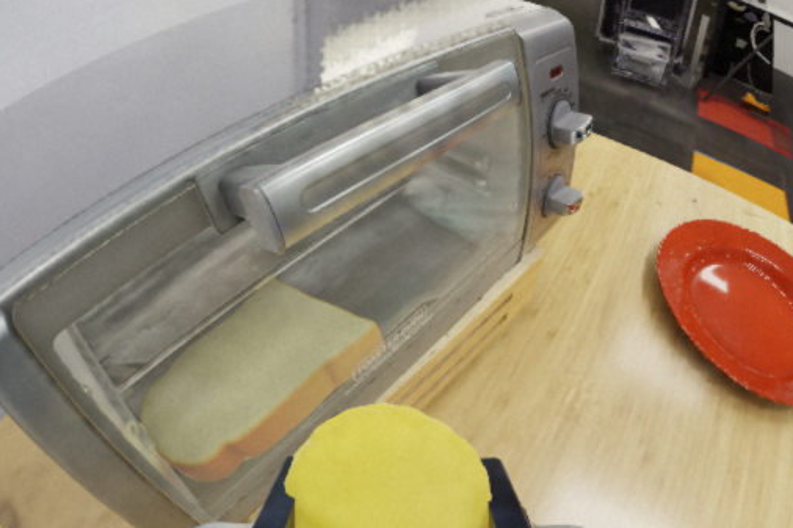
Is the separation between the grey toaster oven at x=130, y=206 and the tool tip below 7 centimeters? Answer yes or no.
no
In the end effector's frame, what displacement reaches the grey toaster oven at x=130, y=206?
left by 8.4 centimeters / up by 7.2 centimeters / forward by 3.7 centimeters
